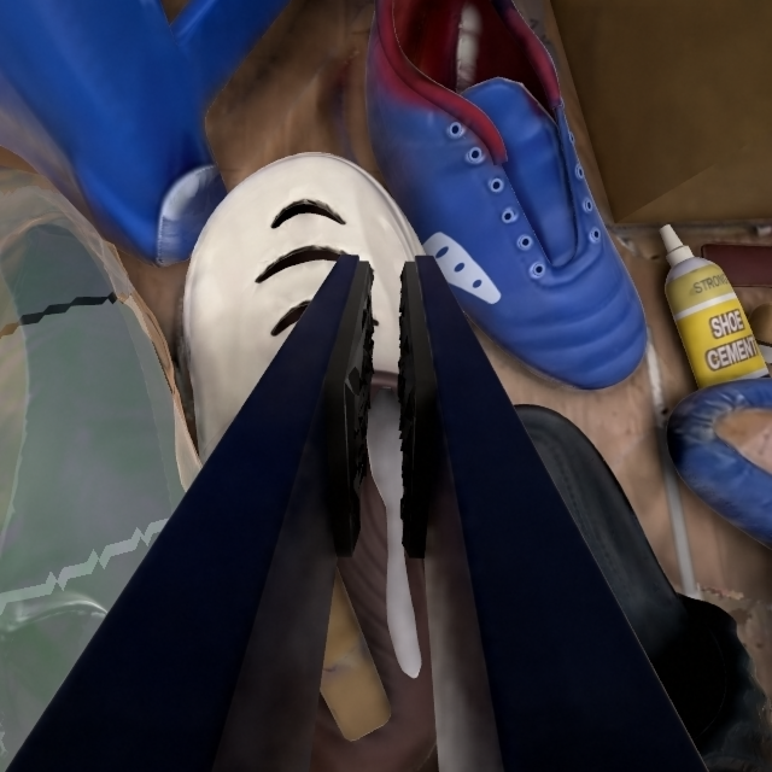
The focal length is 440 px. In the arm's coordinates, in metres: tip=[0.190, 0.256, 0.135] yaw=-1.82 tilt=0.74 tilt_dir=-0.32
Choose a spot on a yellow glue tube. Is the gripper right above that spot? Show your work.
Yellow glue tube: pixel (702, 287)
Where the gripper would land: (378, 374)
Offset right in the image ≈ 0.174 m
Offset up in the image ≈ 0.071 m
Image right, in the arm's axes = (cos(yaw), sin(yaw)) = (cos(-1.82), sin(-1.82)) = (-0.247, -0.969)
Image up, in the arm's axes = (-sin(yaw), cos(yaw)) = (0.969, -0.247)
Move = offset right * image right + offset up * image up = 0.174 * (-0.247, -0.969) + 0.071 * (0.969, -0.247) = (0.026, -0.186) m
New position = tip + move = (0.190, 0.256) + (0.026, -0.186) = (0.216, 0.070) m
Distance to move = sqrt(0.026^2 + (-0.186)^2) = 0.188 m
Lined up (within 0.02 m)? 0.188 >= 0.02, so no
